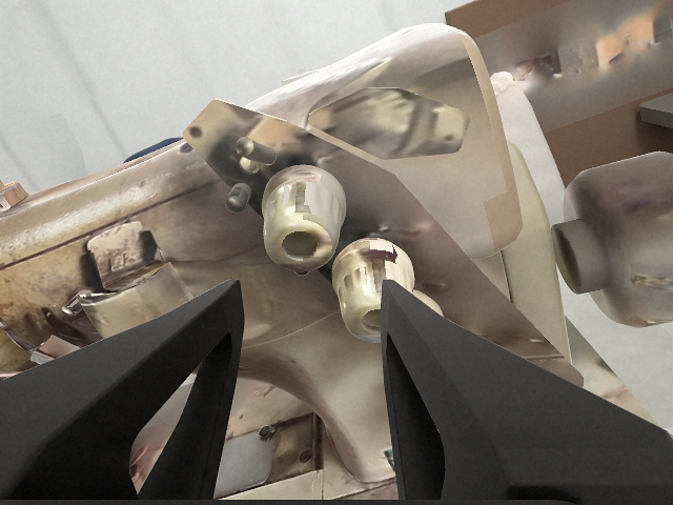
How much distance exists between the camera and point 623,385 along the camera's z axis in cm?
28.1

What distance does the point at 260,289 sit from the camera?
0.696 ft

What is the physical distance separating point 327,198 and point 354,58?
0.093m

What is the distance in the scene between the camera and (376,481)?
0.284 metres

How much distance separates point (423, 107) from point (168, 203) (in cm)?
11.3

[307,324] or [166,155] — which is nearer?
[166,155]

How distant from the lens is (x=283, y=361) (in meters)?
0.240

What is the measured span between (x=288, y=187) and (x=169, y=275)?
8.3 cm

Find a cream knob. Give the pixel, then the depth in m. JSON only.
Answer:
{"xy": [311, 240], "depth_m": 0.138}

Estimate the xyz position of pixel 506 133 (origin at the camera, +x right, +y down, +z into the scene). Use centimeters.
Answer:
(28.8, -20.3, 76.6)

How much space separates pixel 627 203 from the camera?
21.4cm

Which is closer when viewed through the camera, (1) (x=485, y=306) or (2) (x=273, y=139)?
(2) (x=273, y=139)

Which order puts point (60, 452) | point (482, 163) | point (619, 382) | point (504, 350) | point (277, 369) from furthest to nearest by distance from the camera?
1. point (619, 382)
2. point (277, 369)
3. point (482, 163)
4. point (504, 350)
5. point (60, 452)

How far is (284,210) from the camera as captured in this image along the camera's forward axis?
13.3 cm

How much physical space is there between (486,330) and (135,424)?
17.2cm

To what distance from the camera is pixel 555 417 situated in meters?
0.048

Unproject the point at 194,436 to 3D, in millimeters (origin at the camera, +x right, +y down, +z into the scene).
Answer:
(-30, 38, 94)

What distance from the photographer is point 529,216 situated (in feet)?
0.776
